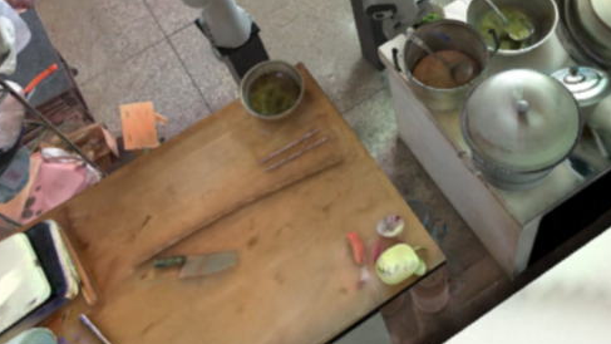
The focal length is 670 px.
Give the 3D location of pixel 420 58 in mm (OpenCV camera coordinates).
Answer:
(428, -421, 2441)

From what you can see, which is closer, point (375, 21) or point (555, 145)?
point (555, 145)

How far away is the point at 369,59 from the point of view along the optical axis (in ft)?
10.608

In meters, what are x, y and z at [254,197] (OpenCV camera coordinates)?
(-0.167, 0.083, 2.210)

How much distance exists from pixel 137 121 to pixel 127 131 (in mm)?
66

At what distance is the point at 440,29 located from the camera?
2.342 m

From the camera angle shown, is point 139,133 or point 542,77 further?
point 139,133

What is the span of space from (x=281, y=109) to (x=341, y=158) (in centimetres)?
28.3

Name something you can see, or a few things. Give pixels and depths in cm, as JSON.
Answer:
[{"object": "steel basin", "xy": [279, 86], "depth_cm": 234.2}, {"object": "steel pot", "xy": [430, 86], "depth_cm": 238.7}, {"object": "steamer lid", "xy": [508, 109], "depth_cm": 191.7}]

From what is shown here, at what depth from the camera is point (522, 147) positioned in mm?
1866

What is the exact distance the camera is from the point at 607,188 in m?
2.382

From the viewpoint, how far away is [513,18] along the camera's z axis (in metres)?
2.405

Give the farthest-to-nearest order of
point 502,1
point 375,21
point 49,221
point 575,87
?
point 375,21 → point 502,1 → point 49,221 → point 575,87

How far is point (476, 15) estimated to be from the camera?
7.978 feet

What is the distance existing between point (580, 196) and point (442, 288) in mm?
596

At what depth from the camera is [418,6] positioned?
2337mm

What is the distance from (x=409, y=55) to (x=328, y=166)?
20.40 inches

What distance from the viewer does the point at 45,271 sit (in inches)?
85.63
